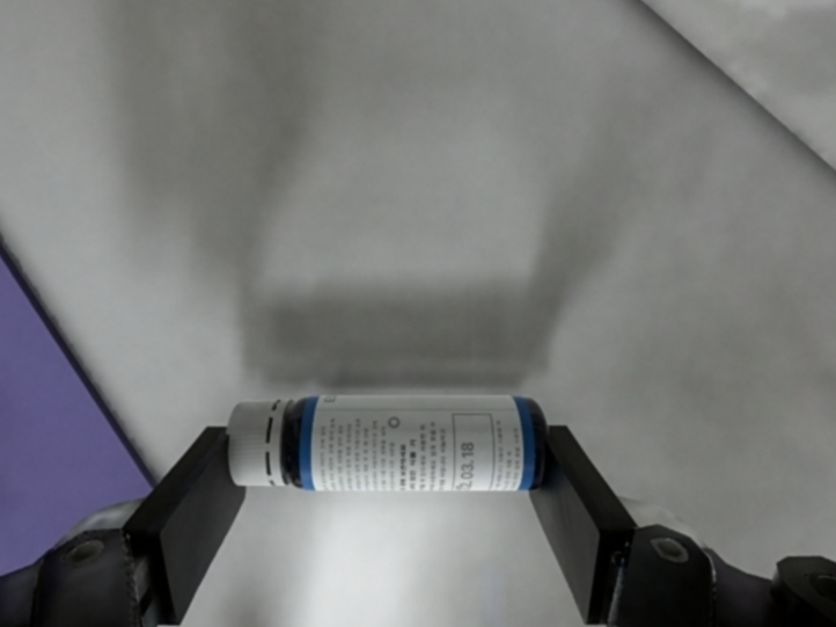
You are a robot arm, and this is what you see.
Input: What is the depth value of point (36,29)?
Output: approximately 4.1 inches
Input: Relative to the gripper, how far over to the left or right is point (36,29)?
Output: left 3.3 inches
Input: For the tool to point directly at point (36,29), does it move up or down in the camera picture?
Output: up
